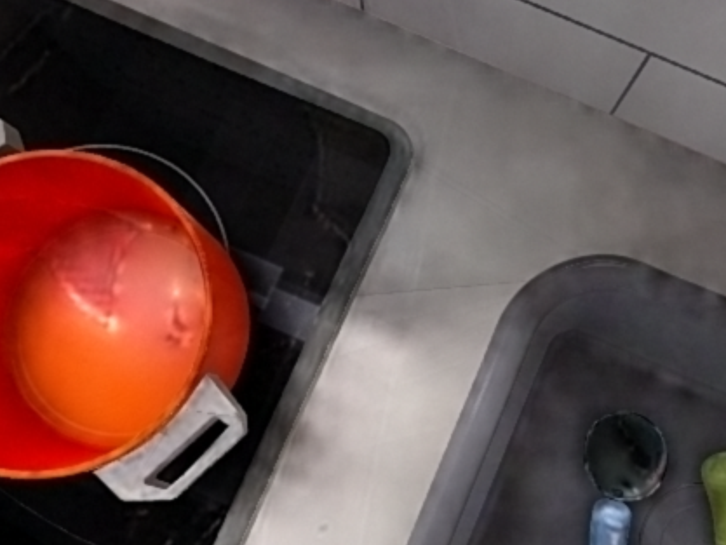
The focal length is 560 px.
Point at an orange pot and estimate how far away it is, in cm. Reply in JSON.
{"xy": [37, 251], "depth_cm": 17.6}
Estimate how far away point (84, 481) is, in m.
0.17
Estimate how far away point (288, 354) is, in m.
0.18
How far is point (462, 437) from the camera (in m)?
0.18
